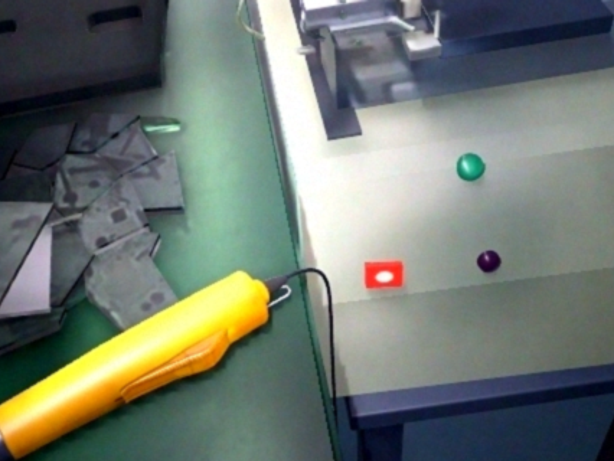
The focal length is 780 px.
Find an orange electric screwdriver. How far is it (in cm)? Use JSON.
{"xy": [140, 350], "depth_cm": 43.5}
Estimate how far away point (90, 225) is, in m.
0.54
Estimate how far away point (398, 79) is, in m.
0.59
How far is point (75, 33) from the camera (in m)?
0.71
